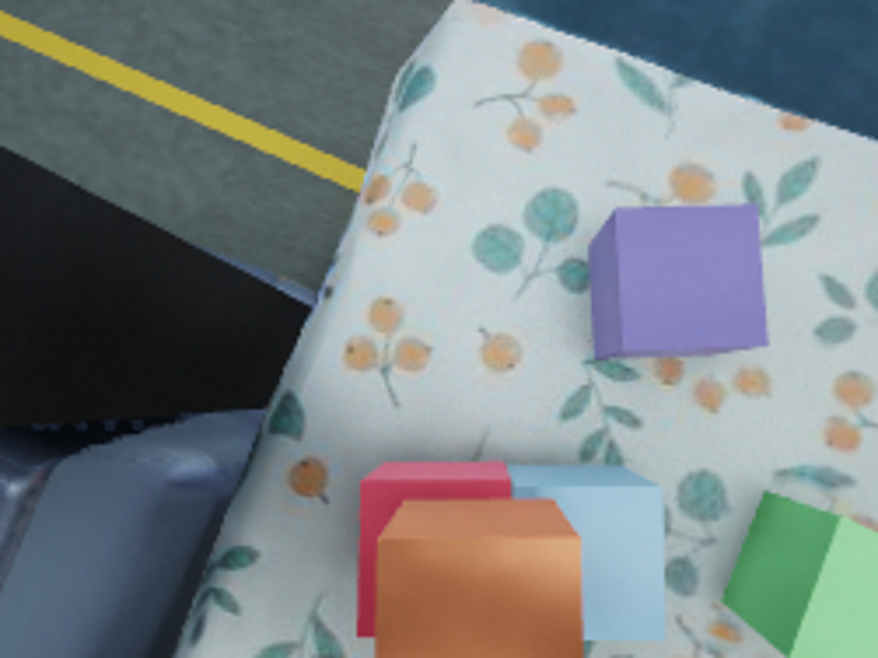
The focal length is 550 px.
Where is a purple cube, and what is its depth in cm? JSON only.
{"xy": [711, 299], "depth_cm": 26.6}
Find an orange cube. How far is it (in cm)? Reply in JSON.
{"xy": [494, 603], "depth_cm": 18.4}
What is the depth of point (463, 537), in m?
0.187
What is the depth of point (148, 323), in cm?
39.8
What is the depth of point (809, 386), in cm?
33.3
